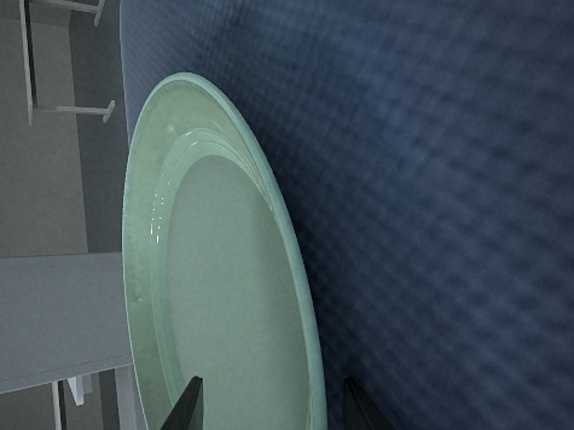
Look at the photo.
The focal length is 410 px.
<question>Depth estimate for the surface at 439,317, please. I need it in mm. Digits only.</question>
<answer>90</answer>
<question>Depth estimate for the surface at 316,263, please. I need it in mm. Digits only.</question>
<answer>126</answer>
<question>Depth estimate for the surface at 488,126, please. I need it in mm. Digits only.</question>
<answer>79</answer>
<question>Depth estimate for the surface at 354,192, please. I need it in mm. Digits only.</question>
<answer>110</answer>
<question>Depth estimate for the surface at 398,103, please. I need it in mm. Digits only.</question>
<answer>96</answer>
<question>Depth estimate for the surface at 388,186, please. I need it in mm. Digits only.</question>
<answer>100</answer>
